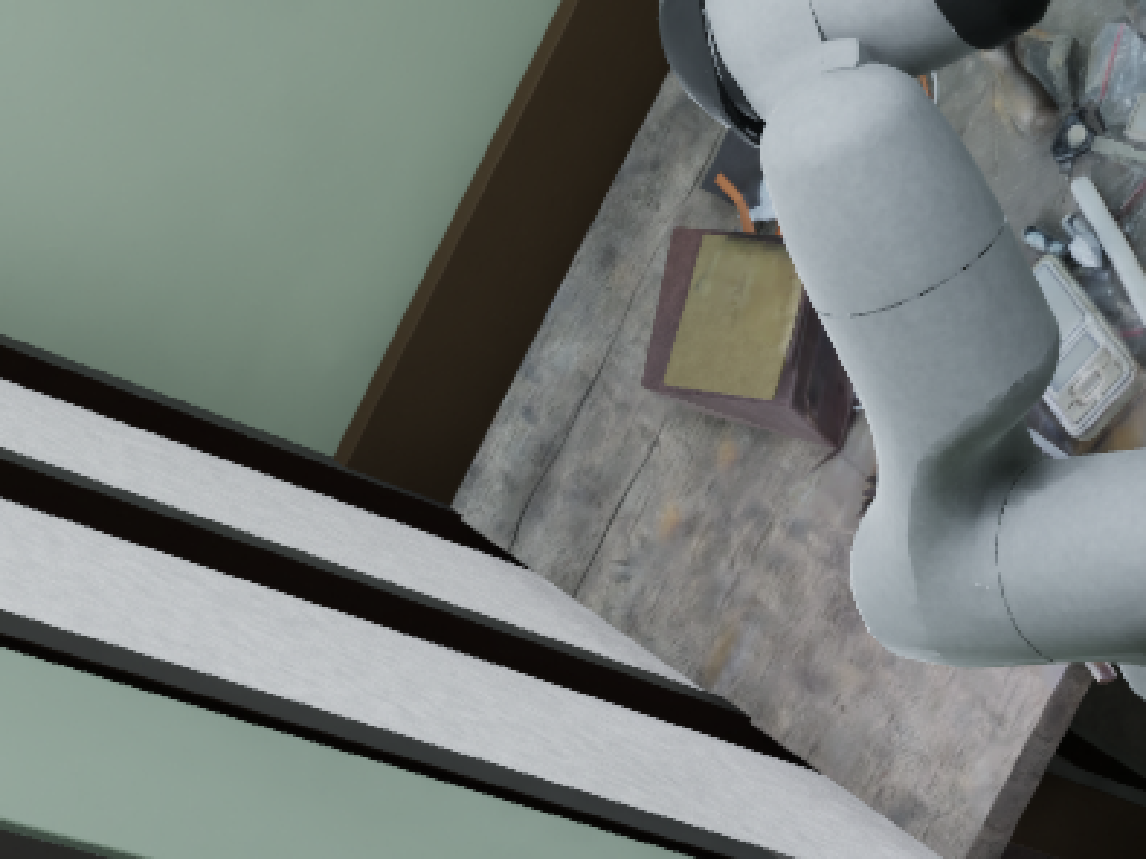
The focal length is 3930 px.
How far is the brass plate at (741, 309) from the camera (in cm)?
272.1
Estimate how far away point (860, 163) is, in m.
1.984
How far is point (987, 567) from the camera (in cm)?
208.2
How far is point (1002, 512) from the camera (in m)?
2.086
